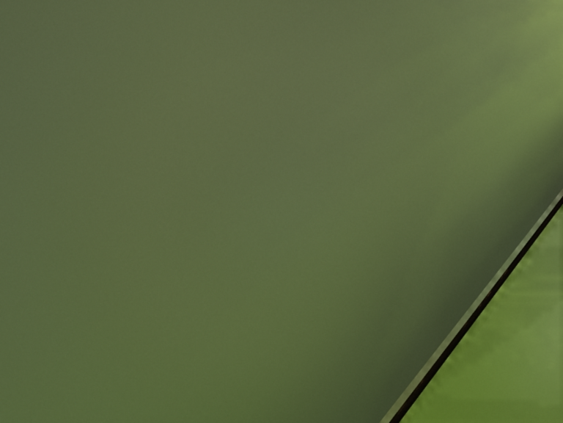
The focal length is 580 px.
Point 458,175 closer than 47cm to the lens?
Yes
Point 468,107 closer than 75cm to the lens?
Yes
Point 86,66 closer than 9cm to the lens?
No
